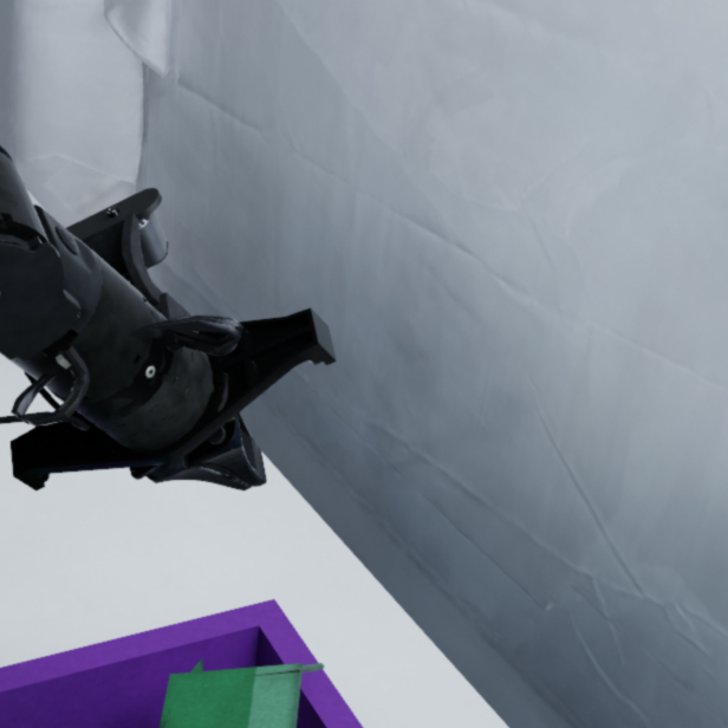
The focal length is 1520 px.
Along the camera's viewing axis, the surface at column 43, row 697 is 0.97 m out.
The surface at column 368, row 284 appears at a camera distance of 1.58 m.
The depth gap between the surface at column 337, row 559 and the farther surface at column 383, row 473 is 0.40 m.
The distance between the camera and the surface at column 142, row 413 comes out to 0.66 m.
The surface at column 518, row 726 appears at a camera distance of 1.53 m.
